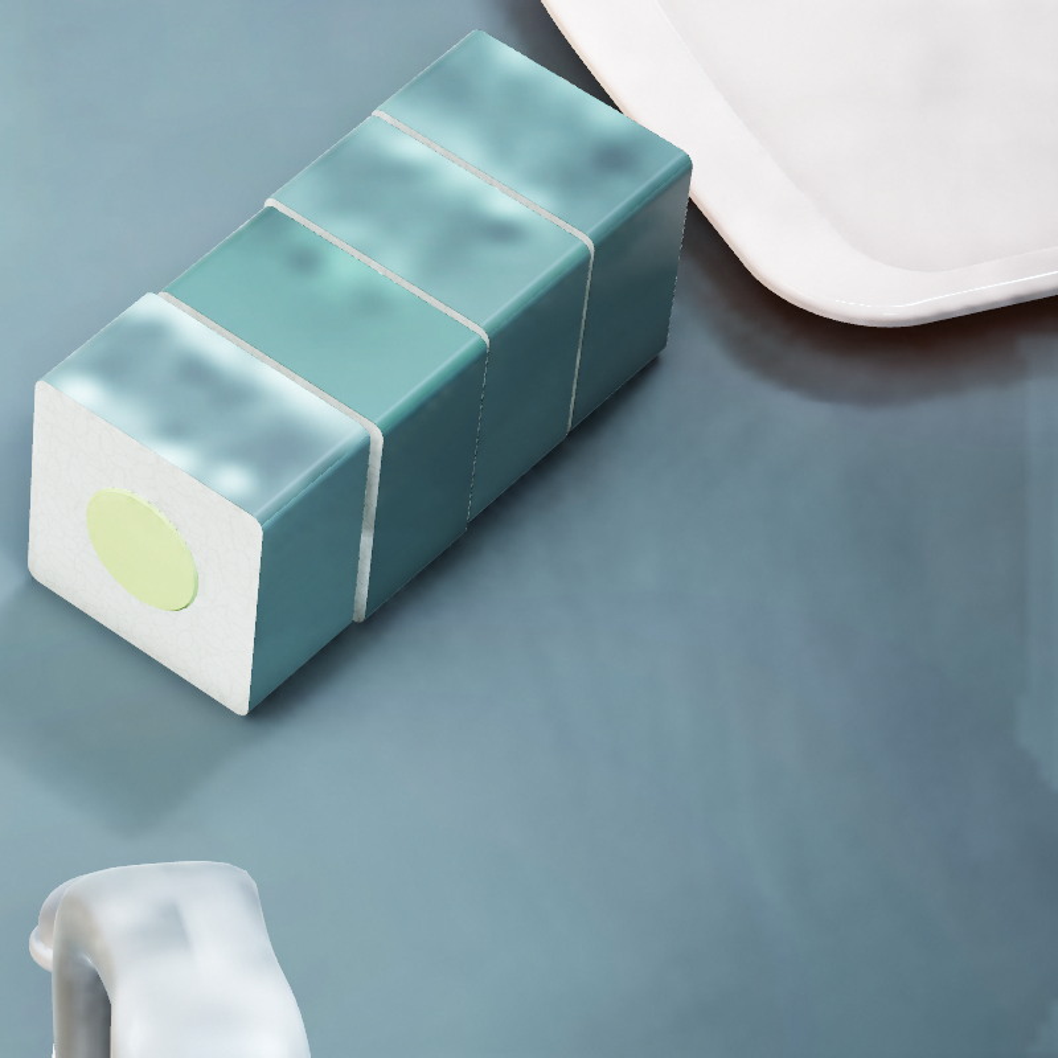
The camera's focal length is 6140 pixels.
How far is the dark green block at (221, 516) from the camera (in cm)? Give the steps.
Real size ≈ 5.0 cm
Opposite edges: (34, 392), (354, 605)
Apparent size = √((354 - 34)² + (605 - 392)²) = 384 px
Distance from the camera = focal length · real size / apparent size = 6140 · 5.0 / 384 = 79.9 cm
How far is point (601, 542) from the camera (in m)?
0.795
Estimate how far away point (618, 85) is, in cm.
83.7
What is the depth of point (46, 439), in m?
0.766
